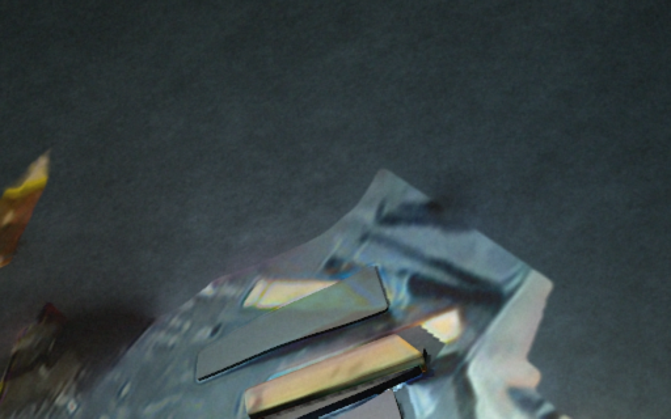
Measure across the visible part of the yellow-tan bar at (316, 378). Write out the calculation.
Real size ≈ 11.8 cm
Edges: (245, 399), (417, 350)
Size in pixels = √((417 − 245)² + (399 − 350)²) = 179 px
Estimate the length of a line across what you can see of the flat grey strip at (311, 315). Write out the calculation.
Real size ≈ 13.9 cm
Edges: (197, 361), (381, 288)
Size in pixels = √((381 − 197)² + (361 − 288)²) = 198 px
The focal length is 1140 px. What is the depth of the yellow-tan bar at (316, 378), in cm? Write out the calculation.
Distance = focal length × real size ÷ size in pixels = 1140 × 11.8 ÷ 179 = 75.2 cm
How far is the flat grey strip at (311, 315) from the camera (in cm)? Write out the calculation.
Distance = focal length × real size ÷ size in pixels = 1140 × 13.9 ÷ 198 = 80.0 cm
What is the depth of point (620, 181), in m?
0.80
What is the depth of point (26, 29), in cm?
125.1
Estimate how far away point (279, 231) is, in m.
0.88
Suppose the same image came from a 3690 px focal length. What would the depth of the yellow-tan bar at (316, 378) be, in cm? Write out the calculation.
Distance = focal length × real size ÷ size in pixels = 3690 × 11.8 ÷ 179 = 243.3 cm
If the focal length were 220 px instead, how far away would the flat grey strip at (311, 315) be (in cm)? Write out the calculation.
Distance = focal length × real size ÷ size in pixels = 220 × 13.9 ÷ 198 = 15.4 cm
